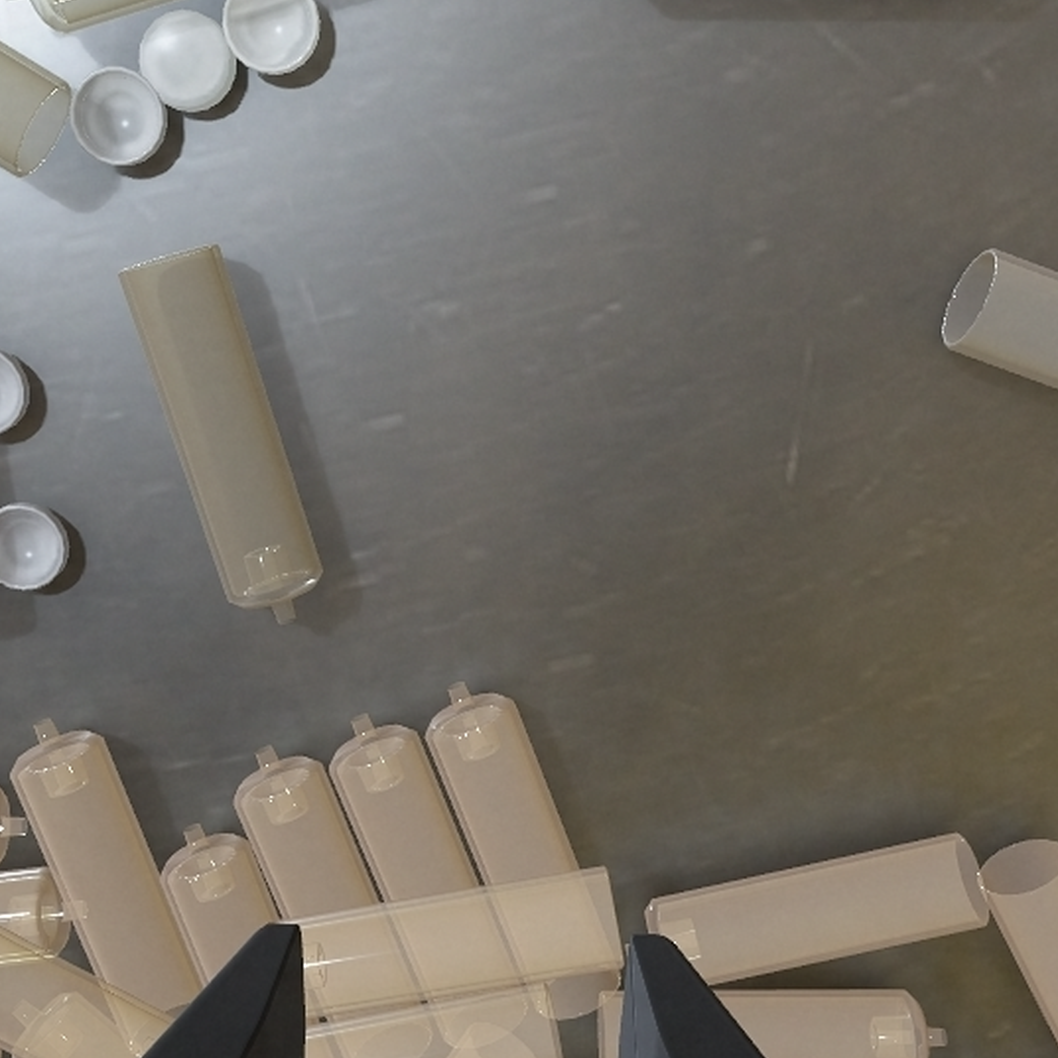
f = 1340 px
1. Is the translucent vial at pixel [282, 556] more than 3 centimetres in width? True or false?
false
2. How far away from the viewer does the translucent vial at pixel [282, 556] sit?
18.8 centimetres
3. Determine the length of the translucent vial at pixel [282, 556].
5.4 centimetres
